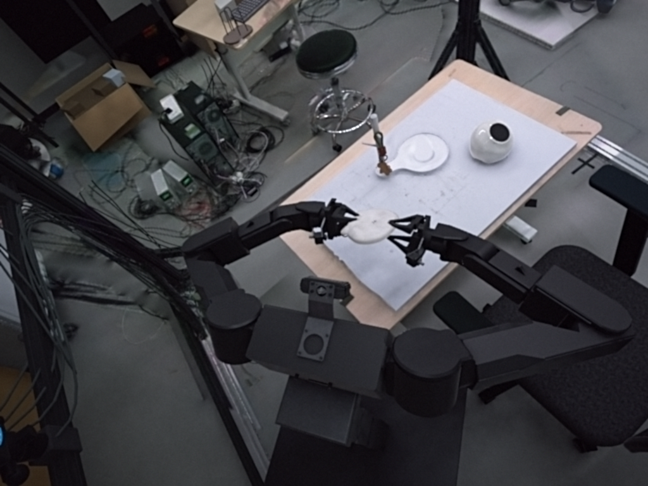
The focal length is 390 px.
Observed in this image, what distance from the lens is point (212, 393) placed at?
68.06 inches

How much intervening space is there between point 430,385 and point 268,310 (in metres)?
0.338

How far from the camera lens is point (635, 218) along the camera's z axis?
1.067m

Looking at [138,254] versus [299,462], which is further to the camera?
[138,254]

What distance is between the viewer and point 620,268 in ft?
4.088

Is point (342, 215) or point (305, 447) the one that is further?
point (305, 447)

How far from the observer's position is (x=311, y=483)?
1.301 m

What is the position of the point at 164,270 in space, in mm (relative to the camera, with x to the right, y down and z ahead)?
(-796, 138, 1966)

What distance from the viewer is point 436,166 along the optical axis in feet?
4.249

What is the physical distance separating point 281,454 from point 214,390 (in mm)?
513

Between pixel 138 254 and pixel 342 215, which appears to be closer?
pixel 342 215

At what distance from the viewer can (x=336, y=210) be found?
106.3 centimetres

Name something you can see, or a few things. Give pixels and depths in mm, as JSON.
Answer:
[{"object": "white plush pouch", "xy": [378, 224], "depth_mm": 1011}, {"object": "green loop keychain", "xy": [381, 152], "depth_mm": 1237}, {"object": "white eggshell shaped bowl", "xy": [493, 139], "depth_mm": 1201}, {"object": "white peg stand", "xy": [420, 147], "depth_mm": 1348}]

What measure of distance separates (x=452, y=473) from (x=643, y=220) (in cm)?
91.4

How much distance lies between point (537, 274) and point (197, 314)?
1581 millimetres

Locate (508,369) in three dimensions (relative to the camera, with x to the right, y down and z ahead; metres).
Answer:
(0.328, 0.226, 0.700)

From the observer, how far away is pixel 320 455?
1.333 metres

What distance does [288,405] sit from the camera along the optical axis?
0.810 meters
